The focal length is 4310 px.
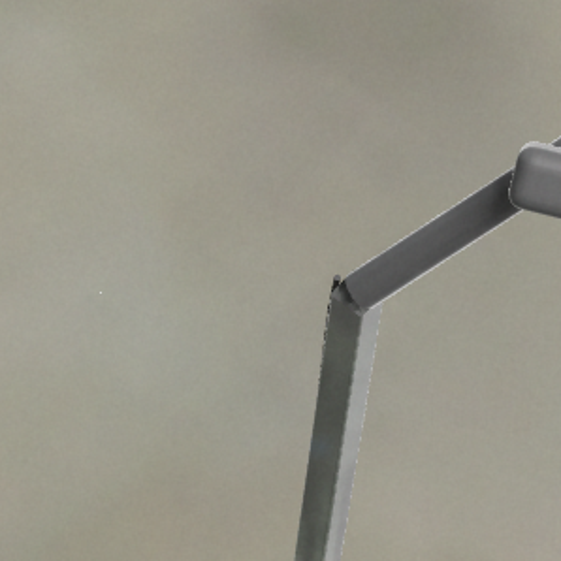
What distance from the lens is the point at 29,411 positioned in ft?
11.542

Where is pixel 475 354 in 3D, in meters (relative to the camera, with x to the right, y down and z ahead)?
(0.161, 0.061, 3.565)

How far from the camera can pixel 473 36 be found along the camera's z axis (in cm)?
372.9

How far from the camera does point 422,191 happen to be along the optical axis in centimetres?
364.5

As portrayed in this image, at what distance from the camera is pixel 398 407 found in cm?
353.6

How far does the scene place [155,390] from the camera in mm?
3533

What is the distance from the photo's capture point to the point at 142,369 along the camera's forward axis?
11.624ft

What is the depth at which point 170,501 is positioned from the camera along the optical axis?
137.05 inches

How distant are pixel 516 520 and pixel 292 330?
0.251 m

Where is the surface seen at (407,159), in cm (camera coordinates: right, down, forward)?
(10.8, -10.3, 366.1)

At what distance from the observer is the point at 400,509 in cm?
348.7

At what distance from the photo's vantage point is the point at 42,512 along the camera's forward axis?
11.386 ft

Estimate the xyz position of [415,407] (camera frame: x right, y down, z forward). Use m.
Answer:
(0.110, 0.104, 3.536)
